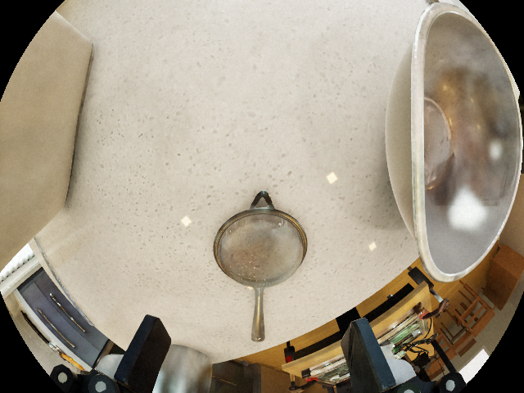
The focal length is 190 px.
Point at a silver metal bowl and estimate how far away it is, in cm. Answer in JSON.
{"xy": [451, 188], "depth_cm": 13.0}
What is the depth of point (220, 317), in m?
0.179
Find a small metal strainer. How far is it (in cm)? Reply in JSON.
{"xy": [237, 251], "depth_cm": 13.1}
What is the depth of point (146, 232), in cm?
14.9
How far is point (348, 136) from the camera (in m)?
0.128
